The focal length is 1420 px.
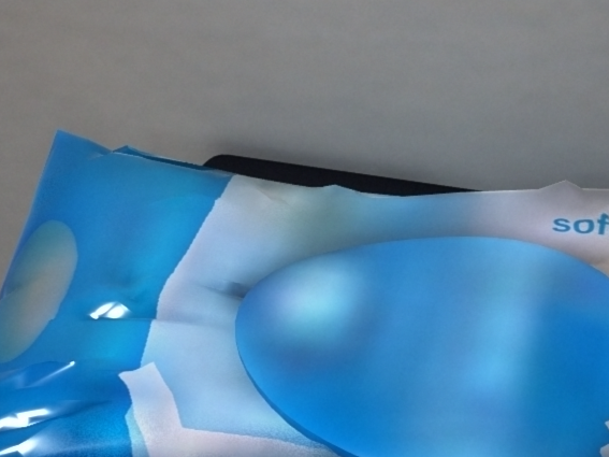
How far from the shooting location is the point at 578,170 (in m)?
0.426

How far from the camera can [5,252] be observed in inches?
21.00

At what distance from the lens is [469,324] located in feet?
1.118

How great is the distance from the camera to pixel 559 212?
37.1cm

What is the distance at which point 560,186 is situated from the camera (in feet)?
1.242

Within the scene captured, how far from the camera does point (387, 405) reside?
32.4 centimetres

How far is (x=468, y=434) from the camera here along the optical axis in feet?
1.033

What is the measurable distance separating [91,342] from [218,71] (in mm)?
126

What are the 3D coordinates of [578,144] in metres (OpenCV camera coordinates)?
(0.081, -0.025, 0.421)

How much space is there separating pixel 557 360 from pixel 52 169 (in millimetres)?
161

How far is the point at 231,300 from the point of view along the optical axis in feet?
1.177

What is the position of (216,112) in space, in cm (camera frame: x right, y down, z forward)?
(-2.8, -3.7, 45.9)

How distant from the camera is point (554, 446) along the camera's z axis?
0.312 m

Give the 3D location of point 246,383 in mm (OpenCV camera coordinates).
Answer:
(-14, 37, 338)
